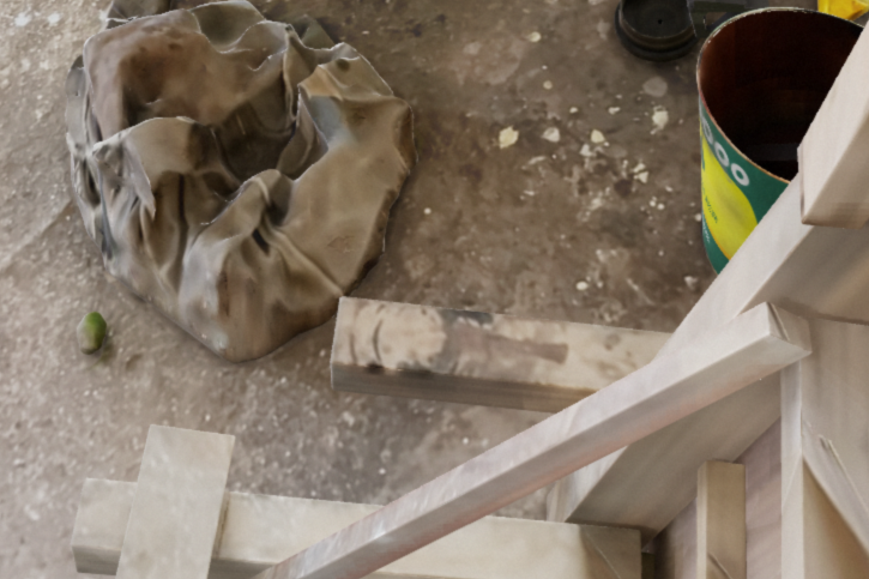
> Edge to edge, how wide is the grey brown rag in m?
0.31 metres
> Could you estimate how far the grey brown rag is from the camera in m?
1.31 metres
